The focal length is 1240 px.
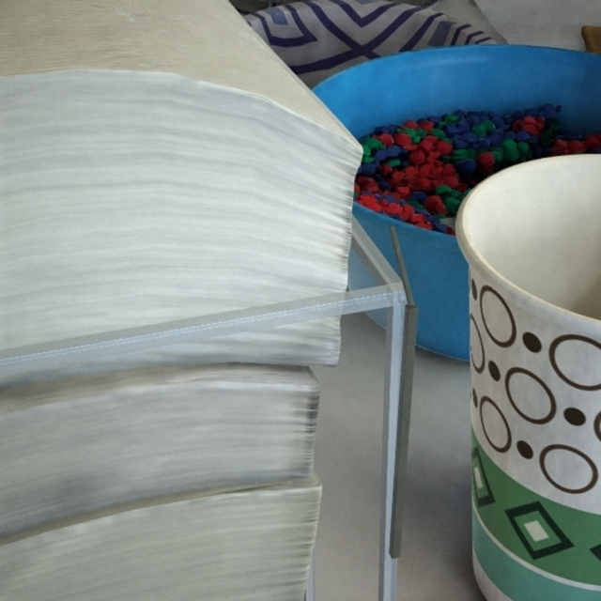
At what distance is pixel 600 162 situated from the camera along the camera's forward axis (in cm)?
33.4

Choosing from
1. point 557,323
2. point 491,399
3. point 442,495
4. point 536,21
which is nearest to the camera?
point 557,323

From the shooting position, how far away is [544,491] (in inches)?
11.98

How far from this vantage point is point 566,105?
20.80 inches

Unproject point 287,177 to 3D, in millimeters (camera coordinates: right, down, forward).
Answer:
(-2, -19, 195)

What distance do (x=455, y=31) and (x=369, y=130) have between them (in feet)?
0.46

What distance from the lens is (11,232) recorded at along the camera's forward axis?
0.18 m

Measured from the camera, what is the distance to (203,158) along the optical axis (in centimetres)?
18.9

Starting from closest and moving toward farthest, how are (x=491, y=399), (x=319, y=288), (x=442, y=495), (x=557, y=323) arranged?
1. (x=319, y=288)
2. (x=557, y=323)
3. (x=491, y=399)
4. (x=442, y=495)

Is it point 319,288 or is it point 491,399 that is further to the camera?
point 491,399

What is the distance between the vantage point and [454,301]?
41.9 cm

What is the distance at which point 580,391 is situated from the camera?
28.0 centimetres

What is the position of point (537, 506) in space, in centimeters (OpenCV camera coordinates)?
(5.9, 5.1, 30.9)

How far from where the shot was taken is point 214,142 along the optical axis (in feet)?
0.62

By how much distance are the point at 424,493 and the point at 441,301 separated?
70 mm

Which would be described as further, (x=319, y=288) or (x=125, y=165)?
(x=319, y=288)

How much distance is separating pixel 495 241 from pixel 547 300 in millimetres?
32

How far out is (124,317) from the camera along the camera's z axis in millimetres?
199

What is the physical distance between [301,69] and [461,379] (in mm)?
268

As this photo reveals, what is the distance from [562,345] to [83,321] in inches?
4.80

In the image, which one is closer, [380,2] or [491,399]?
[491,399]

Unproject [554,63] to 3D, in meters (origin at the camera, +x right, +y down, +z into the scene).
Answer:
(0.108, -0.101, 0.528)

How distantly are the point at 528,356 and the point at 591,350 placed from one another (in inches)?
0.68
